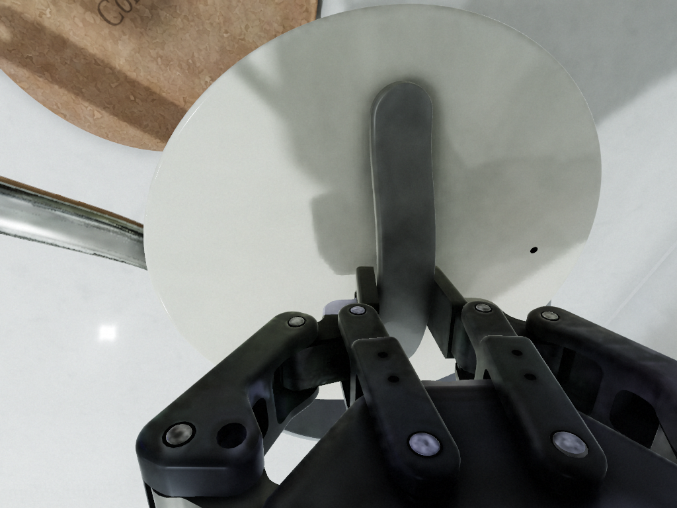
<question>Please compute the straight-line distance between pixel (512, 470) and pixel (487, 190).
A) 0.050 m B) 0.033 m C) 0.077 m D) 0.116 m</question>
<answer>D)</answer>
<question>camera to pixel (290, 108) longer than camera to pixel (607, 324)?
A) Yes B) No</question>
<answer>B)</answer>
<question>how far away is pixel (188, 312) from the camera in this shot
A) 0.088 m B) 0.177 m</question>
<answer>B)</answer>
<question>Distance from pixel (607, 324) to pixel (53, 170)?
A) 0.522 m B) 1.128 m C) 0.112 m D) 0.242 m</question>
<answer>A)</answer>
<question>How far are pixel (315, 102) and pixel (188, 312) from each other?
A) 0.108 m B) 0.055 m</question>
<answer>A)</answer>
